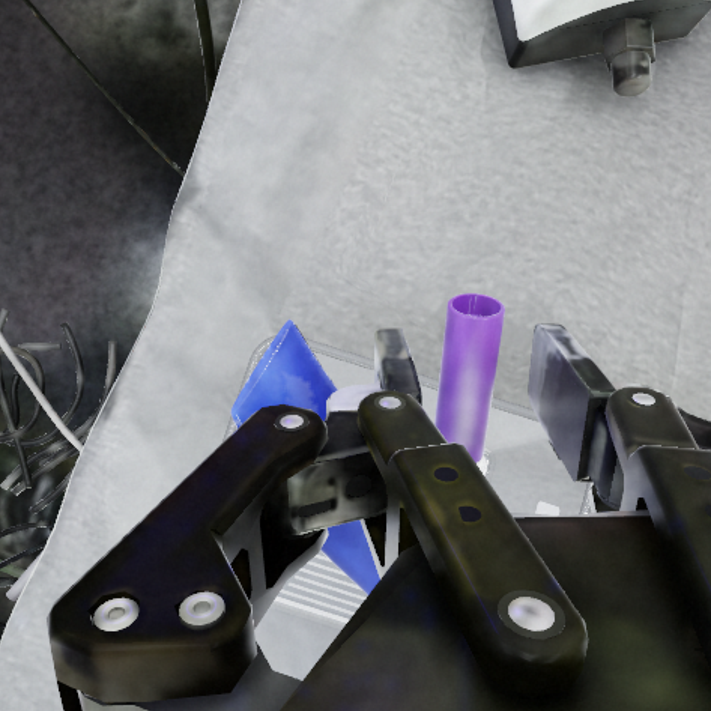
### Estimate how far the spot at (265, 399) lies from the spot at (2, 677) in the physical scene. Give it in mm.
164 millimeters

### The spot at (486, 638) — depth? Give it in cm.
7.0 centimeters

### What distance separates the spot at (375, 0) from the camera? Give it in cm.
27.5 centimeters

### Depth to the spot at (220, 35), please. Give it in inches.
40.7 inches

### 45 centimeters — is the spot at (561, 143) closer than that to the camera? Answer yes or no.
yes

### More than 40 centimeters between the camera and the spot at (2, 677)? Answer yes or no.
no

